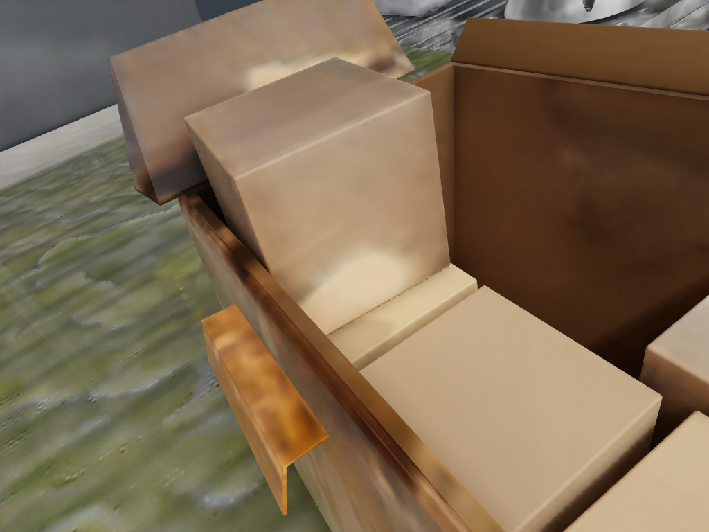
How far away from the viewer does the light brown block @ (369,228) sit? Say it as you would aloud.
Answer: One hundred forty-one millimetres.
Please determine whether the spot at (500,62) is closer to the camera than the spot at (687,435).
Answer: No.
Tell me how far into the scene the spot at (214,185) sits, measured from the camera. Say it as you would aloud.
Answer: One hundred sixty-one millimetres.
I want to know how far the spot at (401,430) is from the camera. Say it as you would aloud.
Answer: Eighty-four millimetres.
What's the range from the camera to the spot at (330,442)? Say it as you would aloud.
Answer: One hundred seventeen millimetres.
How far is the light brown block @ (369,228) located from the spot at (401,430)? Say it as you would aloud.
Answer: Sixty-nine millimetres.
